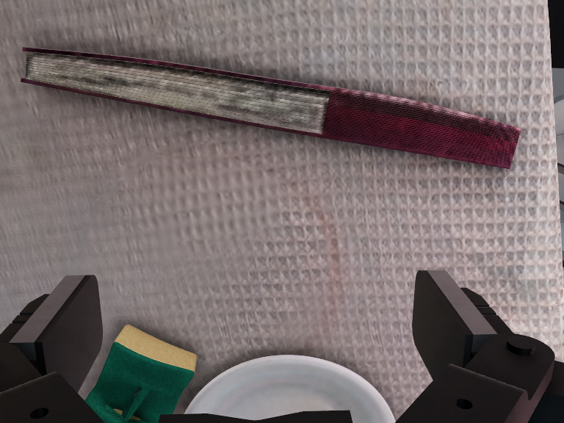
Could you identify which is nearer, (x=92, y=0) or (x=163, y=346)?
(x=92, y=0)

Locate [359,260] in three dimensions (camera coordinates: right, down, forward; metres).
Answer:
(0.057, 0.036, 0.402)

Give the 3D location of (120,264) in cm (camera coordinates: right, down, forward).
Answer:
(-11.7, 3.8, 39.9)

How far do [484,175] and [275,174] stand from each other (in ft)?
0.480

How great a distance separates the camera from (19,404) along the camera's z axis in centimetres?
8.1

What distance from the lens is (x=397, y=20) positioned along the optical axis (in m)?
0.357

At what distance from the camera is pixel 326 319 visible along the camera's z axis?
415mm

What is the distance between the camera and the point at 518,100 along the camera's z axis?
14.63 inches

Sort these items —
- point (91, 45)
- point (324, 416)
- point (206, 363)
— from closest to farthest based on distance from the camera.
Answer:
point (324, 416)
point (91, 45)
point (206, 363)

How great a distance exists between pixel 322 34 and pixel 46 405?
1.045 feet

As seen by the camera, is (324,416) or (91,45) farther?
(91,45)

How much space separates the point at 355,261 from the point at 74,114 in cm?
22.1

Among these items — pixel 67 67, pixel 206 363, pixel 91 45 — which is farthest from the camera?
pixel 206 363

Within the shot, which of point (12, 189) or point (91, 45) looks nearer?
point (91, 45)

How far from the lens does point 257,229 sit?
394mm

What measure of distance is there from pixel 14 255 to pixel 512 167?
36.0 cm

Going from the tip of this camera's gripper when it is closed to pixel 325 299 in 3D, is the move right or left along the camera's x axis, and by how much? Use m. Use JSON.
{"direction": "right", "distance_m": 0.039}

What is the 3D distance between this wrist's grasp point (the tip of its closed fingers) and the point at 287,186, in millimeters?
235

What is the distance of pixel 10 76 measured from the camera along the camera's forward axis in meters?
0.362

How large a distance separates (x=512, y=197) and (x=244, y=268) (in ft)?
0.650

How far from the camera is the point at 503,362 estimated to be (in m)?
0.100

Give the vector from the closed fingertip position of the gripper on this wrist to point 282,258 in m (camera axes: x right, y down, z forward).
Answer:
(0.007, 0.011, 0.245)

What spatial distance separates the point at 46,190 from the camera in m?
0.384

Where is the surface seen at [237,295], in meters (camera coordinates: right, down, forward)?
(-0.033, 0.062, 0.407)

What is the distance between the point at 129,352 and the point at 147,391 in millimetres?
33

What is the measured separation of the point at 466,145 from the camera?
371 mm

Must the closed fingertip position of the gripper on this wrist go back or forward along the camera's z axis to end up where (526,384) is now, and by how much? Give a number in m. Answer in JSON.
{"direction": "back", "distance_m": 0.061}
